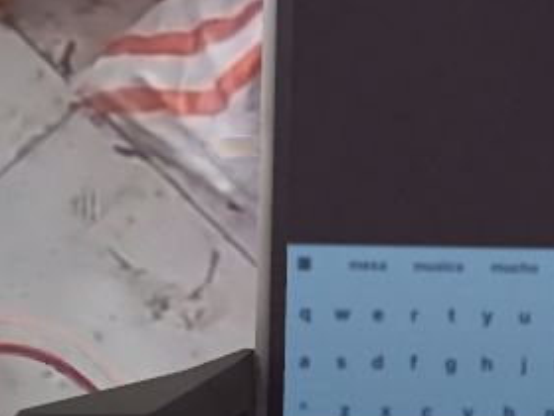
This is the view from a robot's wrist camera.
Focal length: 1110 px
[request] in the picture how much farther away the surface at (72, 280) is than the surface at (297, 317)
[metres] Roughly is fine.
[reply] 1.1
[request] Find out if the surface at (90, 50) is farther than 3 metres from the camera
[reply] No
[request] how far away is the surface at (184, 147) from the camera in this shot
[metres] Roughly is fine.
[reply] 1.4
[request] Camera-wise, the surface at (252, 131) or the surface at (48, 6), which is closer?
[reply] surface at (252, 131)
[request] What is the depth value of the surface at (216, 90) (metres)? Roughly is fine.
[reply] 1.2
[request] What's the spatial distance between the surface at (252, 131) and the surface at (90, 50) (metres)? Roughly is fine.
[reply] 0.3
